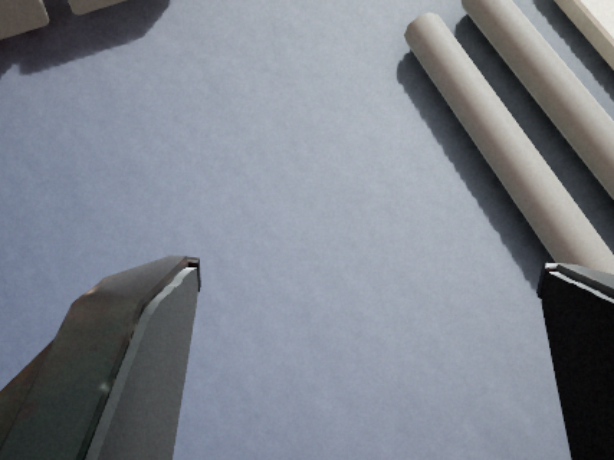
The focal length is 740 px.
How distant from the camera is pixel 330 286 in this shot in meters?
0.242

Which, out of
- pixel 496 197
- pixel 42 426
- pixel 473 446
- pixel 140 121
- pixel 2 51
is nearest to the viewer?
pixel 42 426

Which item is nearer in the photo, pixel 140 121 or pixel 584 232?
pixel 584 232

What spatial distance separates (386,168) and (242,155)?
0.053m

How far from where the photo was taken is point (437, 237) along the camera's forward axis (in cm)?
25.0

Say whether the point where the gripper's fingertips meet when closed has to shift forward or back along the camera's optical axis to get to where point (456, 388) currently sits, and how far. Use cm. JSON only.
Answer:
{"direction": "forward", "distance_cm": 11.3}

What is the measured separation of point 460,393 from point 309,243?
0.070 m

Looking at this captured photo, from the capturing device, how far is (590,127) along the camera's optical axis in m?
0.253

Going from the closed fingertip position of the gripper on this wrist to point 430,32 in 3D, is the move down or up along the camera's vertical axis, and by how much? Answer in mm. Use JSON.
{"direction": "up", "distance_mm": 81}

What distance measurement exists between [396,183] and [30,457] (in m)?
0.212

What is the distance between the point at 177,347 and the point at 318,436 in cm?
13.3

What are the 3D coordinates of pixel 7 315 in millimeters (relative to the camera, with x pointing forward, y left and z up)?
(242, 97, -28)

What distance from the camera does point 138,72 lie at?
0.964 feet

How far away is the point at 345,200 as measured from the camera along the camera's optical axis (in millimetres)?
259

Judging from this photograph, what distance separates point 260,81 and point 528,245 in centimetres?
11.9

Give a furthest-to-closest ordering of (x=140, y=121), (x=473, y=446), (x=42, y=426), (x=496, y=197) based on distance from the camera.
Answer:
(x=140, y=121) > (x=496, y=197) > (x=473, y=446) > (x=42, y=426)

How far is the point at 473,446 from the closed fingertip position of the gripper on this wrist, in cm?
12.4

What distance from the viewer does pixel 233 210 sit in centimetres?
25.9

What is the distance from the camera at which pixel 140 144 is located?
0.276 m

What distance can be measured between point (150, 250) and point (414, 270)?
9.0cm

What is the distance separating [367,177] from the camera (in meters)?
0.264

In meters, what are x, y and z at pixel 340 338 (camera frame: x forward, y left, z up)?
(0.233, -0.010, -0.034)

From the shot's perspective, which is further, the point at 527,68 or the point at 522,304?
the point at 527,68

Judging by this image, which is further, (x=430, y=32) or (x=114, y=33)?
(x=114, y=33)

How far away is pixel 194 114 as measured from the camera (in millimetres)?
282

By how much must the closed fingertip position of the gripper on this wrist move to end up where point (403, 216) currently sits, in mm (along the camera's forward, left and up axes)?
(145, -23, 11)

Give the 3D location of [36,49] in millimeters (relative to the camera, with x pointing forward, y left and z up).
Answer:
(303, 110, 74)
